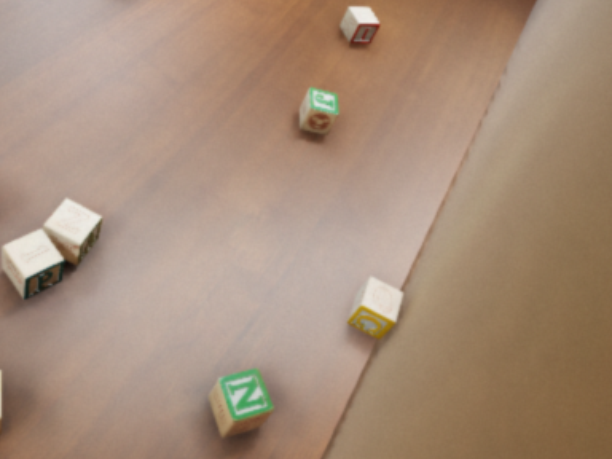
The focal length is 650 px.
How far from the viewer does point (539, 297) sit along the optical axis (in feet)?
0.90

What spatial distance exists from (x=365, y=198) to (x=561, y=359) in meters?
0.40

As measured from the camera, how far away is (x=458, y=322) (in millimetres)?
361

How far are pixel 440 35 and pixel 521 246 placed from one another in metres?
0.56

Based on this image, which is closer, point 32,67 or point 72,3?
point 32,67

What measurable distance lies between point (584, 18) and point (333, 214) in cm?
26.8

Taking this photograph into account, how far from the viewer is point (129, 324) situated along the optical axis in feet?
1.51

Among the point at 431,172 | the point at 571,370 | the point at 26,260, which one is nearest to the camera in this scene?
the point at 571,370

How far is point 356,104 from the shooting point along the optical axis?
69.2 centimetres

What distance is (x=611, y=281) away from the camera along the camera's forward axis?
22.5cm

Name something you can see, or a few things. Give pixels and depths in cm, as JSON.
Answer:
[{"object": "white block", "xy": [356, 26], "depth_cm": 73.7}]

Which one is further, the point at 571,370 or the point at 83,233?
the point at 83,233

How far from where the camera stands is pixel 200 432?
1.426ft

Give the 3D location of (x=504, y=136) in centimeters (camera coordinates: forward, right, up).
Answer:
(57.1, 17.0, 8.1)

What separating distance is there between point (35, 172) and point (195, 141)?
14.3 cm

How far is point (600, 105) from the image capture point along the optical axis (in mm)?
358

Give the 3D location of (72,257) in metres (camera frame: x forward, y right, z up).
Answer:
(0.462, -0.169, -0.020)

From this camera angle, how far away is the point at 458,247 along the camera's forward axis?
1.555 feet
